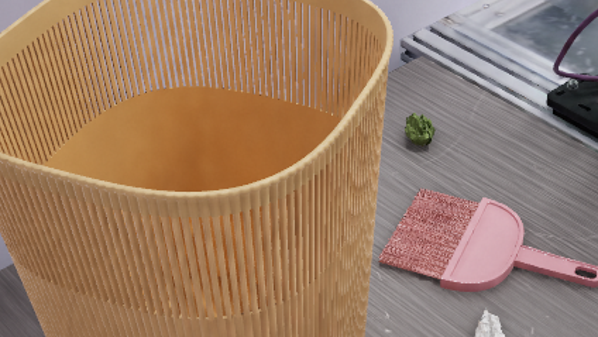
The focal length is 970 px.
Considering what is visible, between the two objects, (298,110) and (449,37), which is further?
(449,37)

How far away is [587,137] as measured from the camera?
1.015 m

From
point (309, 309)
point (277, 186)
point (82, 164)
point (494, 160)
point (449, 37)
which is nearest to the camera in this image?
point (277, 186)

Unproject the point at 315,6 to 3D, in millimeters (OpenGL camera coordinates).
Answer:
(12, 115, -686)

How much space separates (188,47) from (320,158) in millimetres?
250

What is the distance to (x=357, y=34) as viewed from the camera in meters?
0.674

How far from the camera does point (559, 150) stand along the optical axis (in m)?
1.001

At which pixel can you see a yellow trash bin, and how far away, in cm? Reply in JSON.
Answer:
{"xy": [114, 303], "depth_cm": 58.7}

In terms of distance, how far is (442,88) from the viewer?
43.37 inches

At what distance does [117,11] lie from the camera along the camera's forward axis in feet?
2.365

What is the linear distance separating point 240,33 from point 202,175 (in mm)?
144

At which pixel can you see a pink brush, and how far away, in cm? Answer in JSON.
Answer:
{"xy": [432, 240], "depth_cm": 89.3}

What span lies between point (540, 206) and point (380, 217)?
0.158 meters

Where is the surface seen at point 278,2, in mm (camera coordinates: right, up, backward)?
(-14, 120, -699)

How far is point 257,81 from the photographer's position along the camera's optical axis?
747 millimetres

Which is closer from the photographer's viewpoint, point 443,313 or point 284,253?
point 284,253

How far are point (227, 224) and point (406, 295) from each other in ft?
1.201

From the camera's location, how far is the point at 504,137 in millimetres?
1023

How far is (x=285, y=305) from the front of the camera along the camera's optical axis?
1.913 feet
